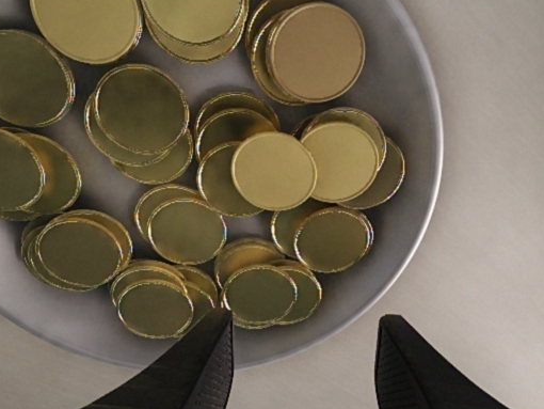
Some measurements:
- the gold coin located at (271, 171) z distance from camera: 166 millimetres
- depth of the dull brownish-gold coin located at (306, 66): 150 millimetres
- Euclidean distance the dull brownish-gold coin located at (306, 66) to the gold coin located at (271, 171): 41 millimetres
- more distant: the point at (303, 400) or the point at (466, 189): the point at (303, 400)
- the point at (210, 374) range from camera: 99 millimetres
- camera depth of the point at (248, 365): 210 millimetres
